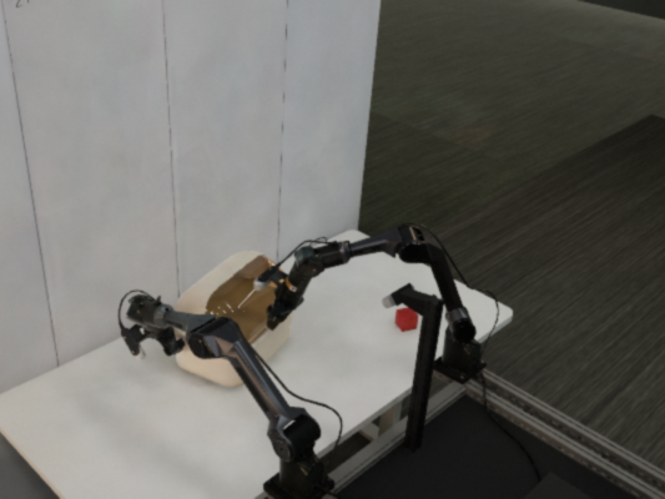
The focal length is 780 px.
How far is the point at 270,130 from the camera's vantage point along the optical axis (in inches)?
91.91

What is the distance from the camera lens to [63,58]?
1.76 meters

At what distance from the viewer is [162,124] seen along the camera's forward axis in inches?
80.41

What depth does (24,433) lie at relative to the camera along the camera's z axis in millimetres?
1888

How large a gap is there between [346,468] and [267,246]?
3.118ft

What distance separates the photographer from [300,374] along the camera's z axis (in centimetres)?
214.0

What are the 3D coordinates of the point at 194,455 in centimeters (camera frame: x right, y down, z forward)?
(-33.0, 49.1, 186.1)

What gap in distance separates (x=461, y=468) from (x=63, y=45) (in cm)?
132.8

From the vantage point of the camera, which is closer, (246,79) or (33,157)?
(33,157)

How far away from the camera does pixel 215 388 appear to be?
2071mm

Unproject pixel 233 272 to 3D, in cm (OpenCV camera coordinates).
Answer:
(-26.2, 6.1, 207.9)

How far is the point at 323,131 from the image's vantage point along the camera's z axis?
251.8 cm

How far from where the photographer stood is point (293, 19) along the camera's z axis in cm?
221.7

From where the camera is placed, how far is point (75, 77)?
180.2cm

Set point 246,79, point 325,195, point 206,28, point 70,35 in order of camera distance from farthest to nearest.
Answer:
point 325,195 > point 246,79 > point 206,28 > point 70,35

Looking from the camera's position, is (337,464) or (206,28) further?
(337,464)

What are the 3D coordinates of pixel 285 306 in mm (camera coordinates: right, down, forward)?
(-121, 145, 2005)

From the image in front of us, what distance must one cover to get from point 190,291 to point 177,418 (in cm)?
32.4

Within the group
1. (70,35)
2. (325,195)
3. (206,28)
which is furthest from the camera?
(325,195)

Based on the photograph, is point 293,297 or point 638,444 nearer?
point 293,297

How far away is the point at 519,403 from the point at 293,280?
67.0cm

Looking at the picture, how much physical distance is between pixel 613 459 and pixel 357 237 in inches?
47.77

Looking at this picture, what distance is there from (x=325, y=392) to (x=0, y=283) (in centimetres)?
86.0
